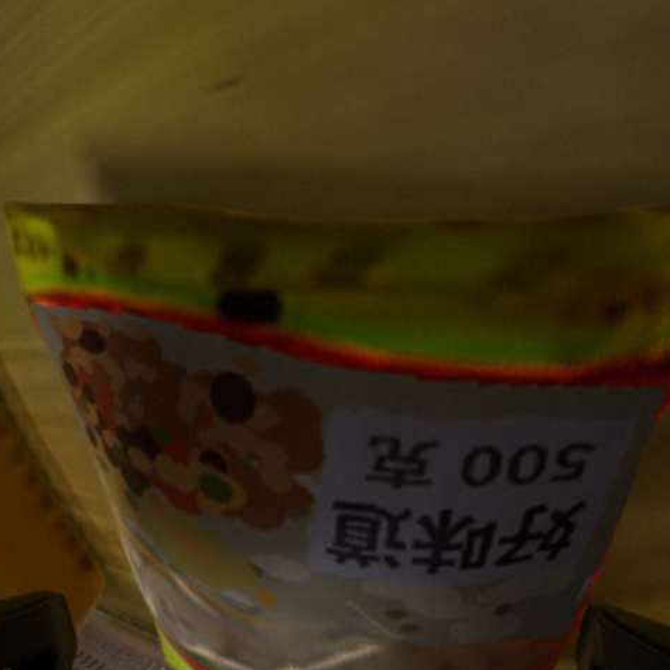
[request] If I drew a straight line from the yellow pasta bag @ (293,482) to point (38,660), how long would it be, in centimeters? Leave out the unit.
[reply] 6.3
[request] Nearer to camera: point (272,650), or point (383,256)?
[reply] point (383,256)
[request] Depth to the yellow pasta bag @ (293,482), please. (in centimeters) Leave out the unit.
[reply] 7.9
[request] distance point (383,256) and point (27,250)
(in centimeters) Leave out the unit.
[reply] 8.0
